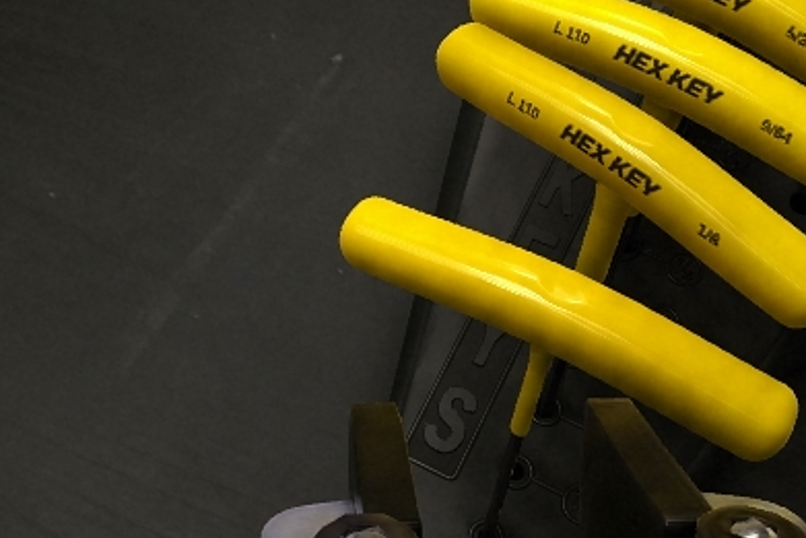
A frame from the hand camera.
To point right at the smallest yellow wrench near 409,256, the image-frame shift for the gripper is up.
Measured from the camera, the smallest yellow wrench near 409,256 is 7 inches away.
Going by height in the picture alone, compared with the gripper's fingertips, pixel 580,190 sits higher.
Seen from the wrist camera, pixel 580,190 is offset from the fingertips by 2 inches to the right.
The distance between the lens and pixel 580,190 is 11 inches.
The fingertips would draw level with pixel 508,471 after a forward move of 2 inches.
